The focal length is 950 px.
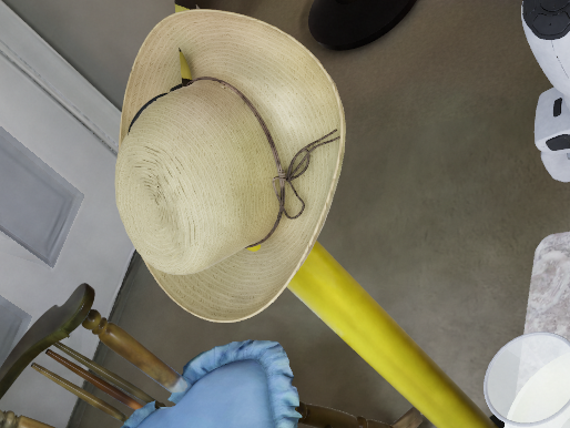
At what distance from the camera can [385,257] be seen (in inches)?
80.40

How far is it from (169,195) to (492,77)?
4.670ft

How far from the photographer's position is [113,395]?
1.538m

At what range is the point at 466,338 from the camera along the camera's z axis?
1812 millimetres

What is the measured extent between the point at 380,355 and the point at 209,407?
0.385 meters

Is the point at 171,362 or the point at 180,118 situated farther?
the point at 171,362

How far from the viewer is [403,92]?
2300mm

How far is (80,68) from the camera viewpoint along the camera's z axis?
7.998 feet

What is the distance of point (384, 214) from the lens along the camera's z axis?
2.114m

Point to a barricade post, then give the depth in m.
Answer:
(354,1), 2.508 m

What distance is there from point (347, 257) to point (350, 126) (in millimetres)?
392

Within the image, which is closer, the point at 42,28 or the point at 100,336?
the point at 100,336

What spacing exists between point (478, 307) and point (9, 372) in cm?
88.5

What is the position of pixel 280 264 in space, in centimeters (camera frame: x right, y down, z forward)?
(-0.5, 5.3, 99.4)

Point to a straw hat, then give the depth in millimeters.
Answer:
(170, 184), 877 millimeters

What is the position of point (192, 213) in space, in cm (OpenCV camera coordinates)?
(-8.7, -0.1, 88.3)

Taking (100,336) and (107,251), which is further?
(107,251)

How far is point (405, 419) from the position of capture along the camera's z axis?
1672mm

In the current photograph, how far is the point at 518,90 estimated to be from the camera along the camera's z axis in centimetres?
208.6
